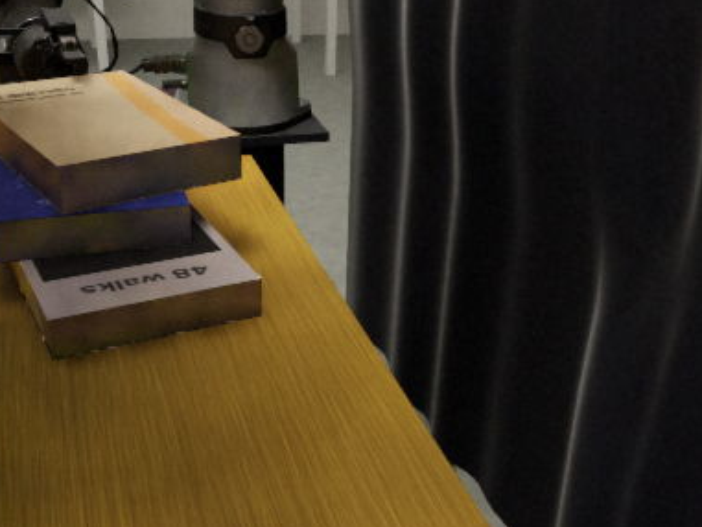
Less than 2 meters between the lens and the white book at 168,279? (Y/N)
Y
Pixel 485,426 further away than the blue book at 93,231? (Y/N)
Y
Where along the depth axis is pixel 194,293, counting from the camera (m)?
0.764 meters
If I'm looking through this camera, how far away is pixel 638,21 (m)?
1.081 meters
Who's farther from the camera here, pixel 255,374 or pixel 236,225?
pixel 236,225
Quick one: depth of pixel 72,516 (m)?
0.571 meters
